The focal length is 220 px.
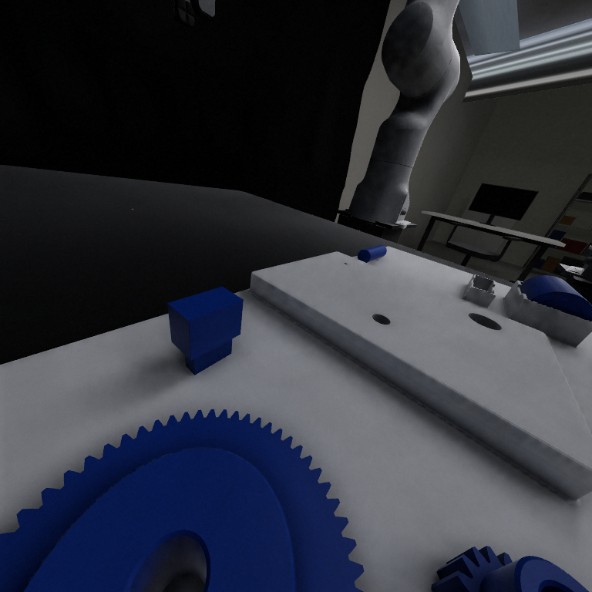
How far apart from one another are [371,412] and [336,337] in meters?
0.035

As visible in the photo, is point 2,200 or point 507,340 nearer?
point 507,340

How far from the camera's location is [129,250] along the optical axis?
0.572 ft

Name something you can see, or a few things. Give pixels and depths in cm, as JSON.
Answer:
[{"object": "thick blue cylinder", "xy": [566, 298], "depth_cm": 15.3}, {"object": "blue peg", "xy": [206, 337], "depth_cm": 7.4}]

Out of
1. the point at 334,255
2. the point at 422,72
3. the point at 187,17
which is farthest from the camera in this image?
the point at 422,72

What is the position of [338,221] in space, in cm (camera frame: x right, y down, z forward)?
(12.5, -21.7, 64.9)

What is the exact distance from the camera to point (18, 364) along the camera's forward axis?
7.2cm

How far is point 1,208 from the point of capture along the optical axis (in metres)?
0.203

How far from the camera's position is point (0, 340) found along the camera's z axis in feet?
0.280

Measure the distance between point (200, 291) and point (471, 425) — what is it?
146mm

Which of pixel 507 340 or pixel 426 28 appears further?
pixel 426 28

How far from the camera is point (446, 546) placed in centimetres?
5.2

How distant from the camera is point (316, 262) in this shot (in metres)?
0.171

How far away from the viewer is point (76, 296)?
116mm

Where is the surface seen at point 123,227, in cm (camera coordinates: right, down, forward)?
(-16.8, -6.6, 21.7)

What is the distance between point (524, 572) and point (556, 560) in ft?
0.124

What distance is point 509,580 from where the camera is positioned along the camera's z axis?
0.036m

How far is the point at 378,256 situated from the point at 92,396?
247 millimetres
